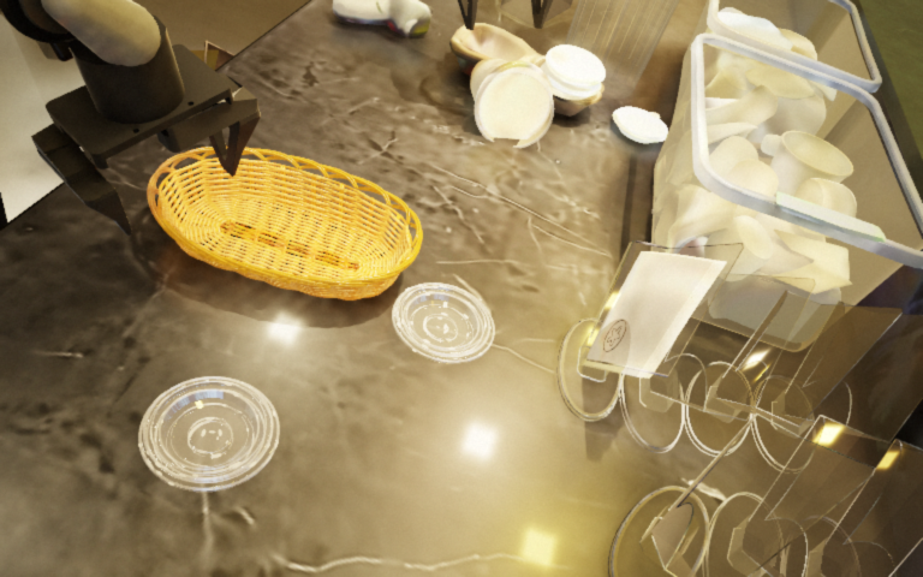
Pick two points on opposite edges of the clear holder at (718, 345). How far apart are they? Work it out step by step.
Physical size ~ 18.7 cm
Edges: (637, 442), (809, 278)
Size in pixels = sqrt((809 - 637)**2 + (442 - 278)**2) = 238 px
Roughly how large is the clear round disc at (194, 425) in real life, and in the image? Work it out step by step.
Physical size ~ 8.4 cm
Edges: (145, 417), (270, 439)
Size in pixels = sqrt((270 - 145)**2 + (439 - 417)**2) = 127 px
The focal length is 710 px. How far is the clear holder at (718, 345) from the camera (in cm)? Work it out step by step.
Depth = focal length * physical size / size in pixels = 710 * 18.7 / 238 = 55.8 cm
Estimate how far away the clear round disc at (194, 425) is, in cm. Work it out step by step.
Depth = focal length * physical size / size in pixels = 710 * 8.4 / 127 = 47.0 cm
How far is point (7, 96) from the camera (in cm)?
203.3
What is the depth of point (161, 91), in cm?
45.2
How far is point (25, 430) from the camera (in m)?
0.474
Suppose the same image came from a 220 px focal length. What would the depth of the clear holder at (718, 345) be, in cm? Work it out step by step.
Depth = focal length * physical size / size in pixels = 220 * 18.7 / 238 = 17.3 cm
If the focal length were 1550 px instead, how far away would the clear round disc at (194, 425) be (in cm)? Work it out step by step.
Depth = focal length * physical size / size in pixels = 1550 * 8.4 / 127 = 102.5 cm
